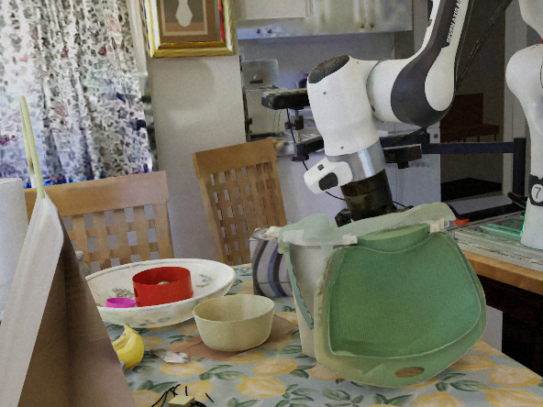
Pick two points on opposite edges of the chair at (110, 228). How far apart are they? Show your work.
Actual span ~ 22.2 cm
Edges: (104, 178), (115, 257)
Span in the image = sqrt((115 - 104)**2 + (257 - 178)**2) = 80 px
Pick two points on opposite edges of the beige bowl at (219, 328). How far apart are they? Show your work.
Actual span ~ 13.1 cm
Edges: (196, 322), (271, 322)
Span in the image = 271 - 196 = 75 px
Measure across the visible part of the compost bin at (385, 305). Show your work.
Actual span ~ 29.8 cm
Edges: (296, 313), (485, 295)
Span in the image = sqrt((485 - 296)**2 + (313 - 295)**2) = 190 px
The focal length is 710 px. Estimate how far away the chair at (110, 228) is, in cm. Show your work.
Depth = focal length * actual span / span in the image = 710 * 22.2 / 80 = 197.0 cm
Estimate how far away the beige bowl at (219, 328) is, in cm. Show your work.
Depth = focal length * actual span / span in the image = 710 * 13.1 / 75 = 124.0 cm
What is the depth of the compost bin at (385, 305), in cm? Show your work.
Depth = focal length * actual span / span in the image = 710 * 29.8 / 190 = 111.4 cm
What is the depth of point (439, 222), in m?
1.094
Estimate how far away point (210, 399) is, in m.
1.066
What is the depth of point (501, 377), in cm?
108.5
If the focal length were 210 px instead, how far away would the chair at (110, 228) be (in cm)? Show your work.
Depth = focal length * actual span / span in the image = 210 * 22.2 / 80 = 58.3 cm
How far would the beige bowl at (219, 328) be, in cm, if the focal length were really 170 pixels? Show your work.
Depth = focal length * actual span / span in the image = 170 * 13.1 / 75 = 29.7 cm
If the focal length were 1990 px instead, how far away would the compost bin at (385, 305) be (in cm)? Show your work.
Depth = focal length * actual span / span in the image = 1990 * 29.8 / 190 = 312.1 cm
